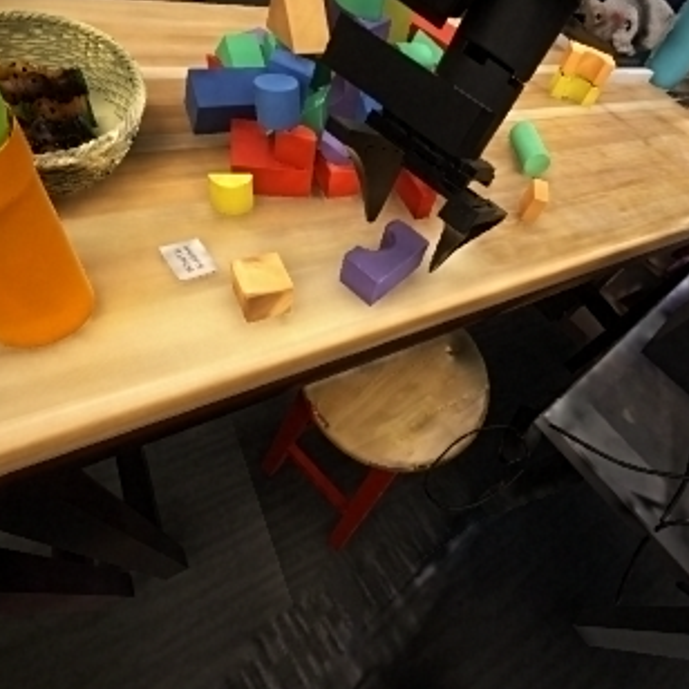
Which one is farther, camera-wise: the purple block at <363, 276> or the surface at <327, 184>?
the surface at <327, 184>
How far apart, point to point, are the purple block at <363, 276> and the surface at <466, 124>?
18.3 centimetres
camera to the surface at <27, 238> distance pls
24.5 centimetres
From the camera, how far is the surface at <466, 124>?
17.9 centimetres
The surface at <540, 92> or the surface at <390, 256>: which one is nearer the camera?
the surface at <390, 256>
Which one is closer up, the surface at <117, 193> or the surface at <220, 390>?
the surface at <220, 390>
